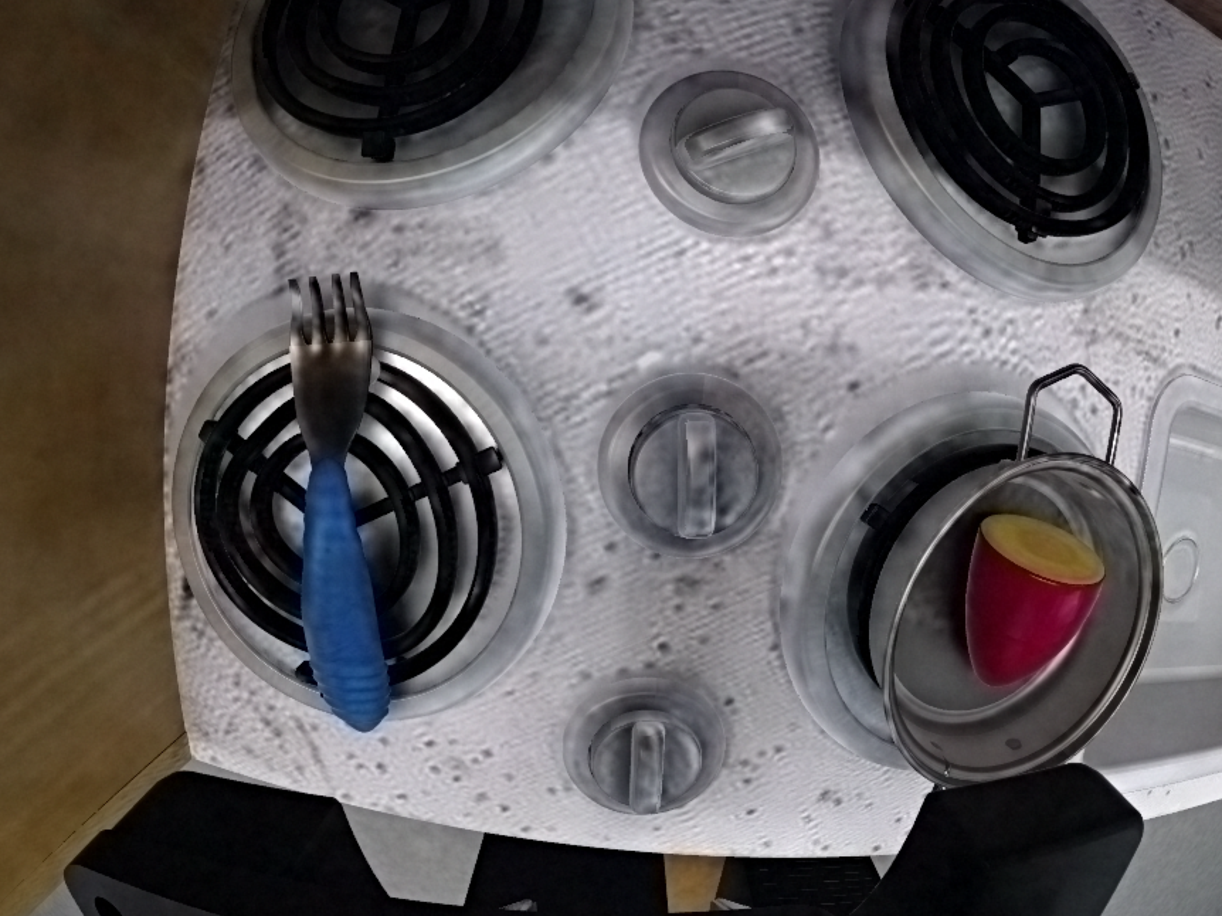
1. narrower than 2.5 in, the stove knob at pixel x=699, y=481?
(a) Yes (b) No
a
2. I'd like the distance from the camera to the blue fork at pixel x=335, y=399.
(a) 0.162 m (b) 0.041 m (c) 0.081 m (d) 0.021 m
a
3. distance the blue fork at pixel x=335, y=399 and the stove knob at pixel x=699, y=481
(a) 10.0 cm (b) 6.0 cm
a
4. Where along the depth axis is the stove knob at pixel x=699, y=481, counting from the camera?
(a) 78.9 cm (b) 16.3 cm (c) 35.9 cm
b
